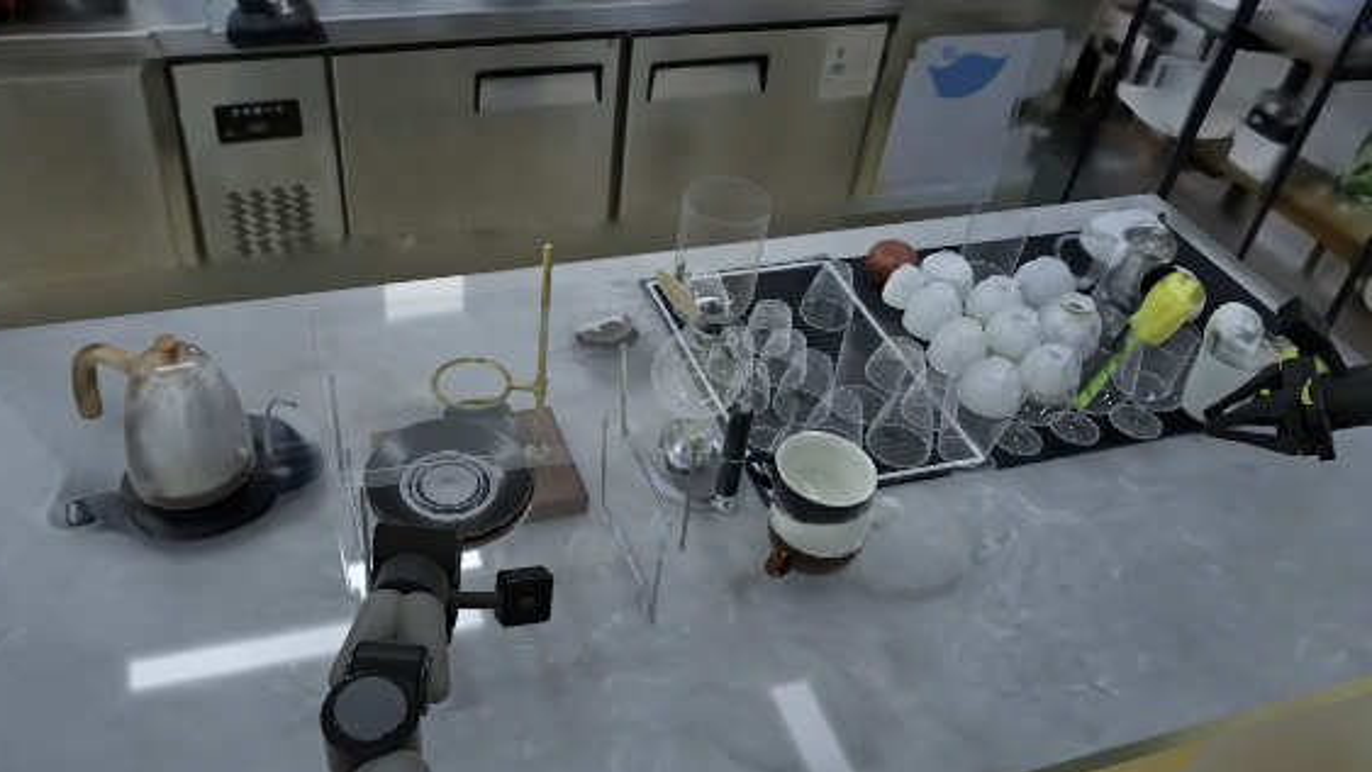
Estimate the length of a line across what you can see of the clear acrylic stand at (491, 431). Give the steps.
Actual size ≈ 32.7 cm
Edge pixels: (326, 452), (706, 405)
Size in the image = √((706 − 326)² + (452 − 405)²) = 383 px
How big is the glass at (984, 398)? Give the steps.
Actual size ≈ 16.3 cm
Edge pixels: (961, 467), (1005, 336)
Size in the image = √((1005 − 961)² + (467 − 336)²) = 138 px
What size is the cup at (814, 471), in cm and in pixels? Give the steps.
Actual size ≈ 10.8 cm
Edge pixels: (782, 441), (859, 513)
Size in the image = √((859 − 782)² + (513 − 441)²) = 105 px
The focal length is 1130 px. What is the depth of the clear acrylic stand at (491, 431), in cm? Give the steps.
Depth = focal length × actual size / size in the image = 1130 × 32.7 / 383 = 96.5 cm
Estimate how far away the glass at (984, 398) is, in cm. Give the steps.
Depth = focal length × actual size / size in the image = 1130 × 16.3 / 138 = 133.5 cm
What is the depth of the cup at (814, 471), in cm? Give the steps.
Depth = focal length × actual size / size in the image = 1130 × 10.8 / 105 = 116.2 cm
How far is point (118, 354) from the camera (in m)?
1.132
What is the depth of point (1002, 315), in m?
1.503
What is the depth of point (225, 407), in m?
1.150
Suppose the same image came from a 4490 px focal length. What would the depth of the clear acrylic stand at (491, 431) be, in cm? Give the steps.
Depth = focal length × actual size / size in the image = 4490 × 32.7 / 383 = 383.3 cm
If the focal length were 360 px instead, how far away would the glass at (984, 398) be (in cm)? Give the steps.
Depth = focal length × actual size / size in the image = 360 × 16.3 / 138 = 42.5 cm
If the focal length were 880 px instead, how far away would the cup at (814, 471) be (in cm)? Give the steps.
Depth = focal length × actual size / size in the image = 880 × 10.8 / 105 = 90.5 cm
